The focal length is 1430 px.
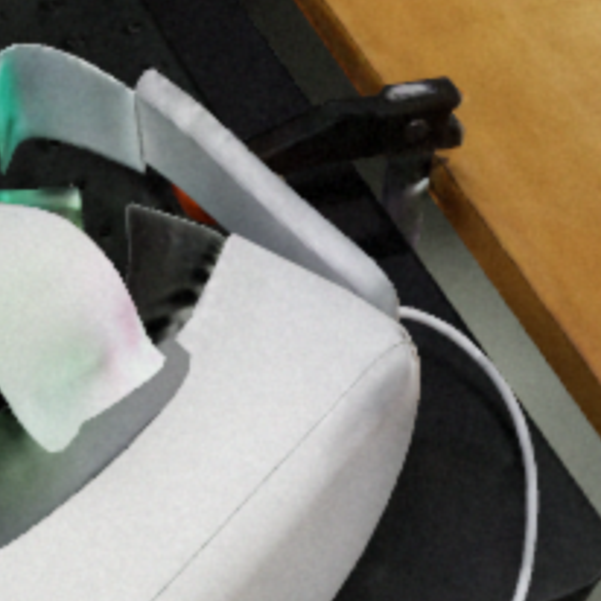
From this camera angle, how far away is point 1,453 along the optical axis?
0.338 m

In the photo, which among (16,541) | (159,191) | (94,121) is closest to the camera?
(16,541)

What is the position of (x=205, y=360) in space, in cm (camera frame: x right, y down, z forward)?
(-2.4, 1.5, 36.3)

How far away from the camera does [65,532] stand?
1.072ft

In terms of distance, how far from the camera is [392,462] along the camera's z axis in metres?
0.400

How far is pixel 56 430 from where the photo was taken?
0.341 m

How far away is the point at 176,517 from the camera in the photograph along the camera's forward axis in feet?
1.086

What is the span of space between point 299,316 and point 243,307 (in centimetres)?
1.5

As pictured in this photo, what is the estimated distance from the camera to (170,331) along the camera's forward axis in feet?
1.208

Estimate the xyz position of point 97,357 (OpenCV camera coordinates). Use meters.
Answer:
(-0.049, 0.014, 0.350)

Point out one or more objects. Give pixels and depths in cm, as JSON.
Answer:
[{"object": "headset", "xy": [115, 506], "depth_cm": 33.2}]

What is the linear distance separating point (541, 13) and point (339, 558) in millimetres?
318

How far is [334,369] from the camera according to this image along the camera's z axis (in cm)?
36.3

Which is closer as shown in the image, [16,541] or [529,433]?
[16,541]

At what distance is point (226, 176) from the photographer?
0.430m

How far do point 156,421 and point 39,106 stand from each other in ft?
0.516

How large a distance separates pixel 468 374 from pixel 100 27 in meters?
0.211
